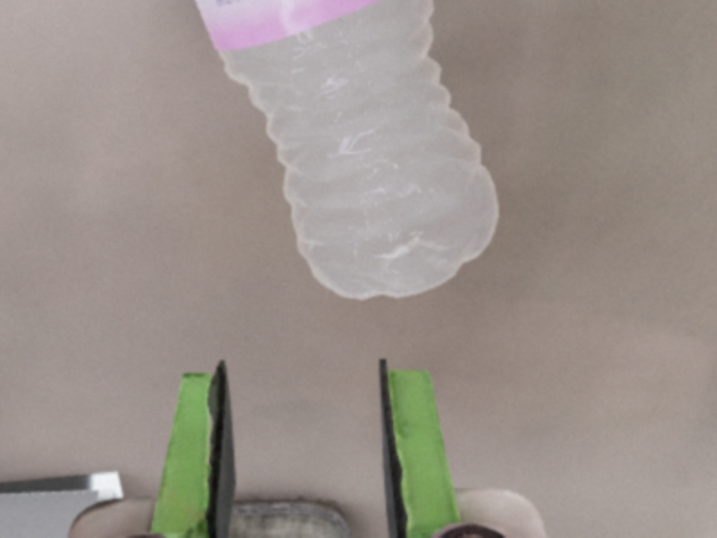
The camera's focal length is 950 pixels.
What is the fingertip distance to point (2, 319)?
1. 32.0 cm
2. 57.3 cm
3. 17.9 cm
3. 17.9 cm
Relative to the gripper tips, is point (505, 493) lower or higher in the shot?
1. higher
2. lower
2. lower
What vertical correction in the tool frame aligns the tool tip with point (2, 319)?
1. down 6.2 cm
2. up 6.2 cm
1. down 6.2 cm
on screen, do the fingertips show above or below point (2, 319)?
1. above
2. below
2. below
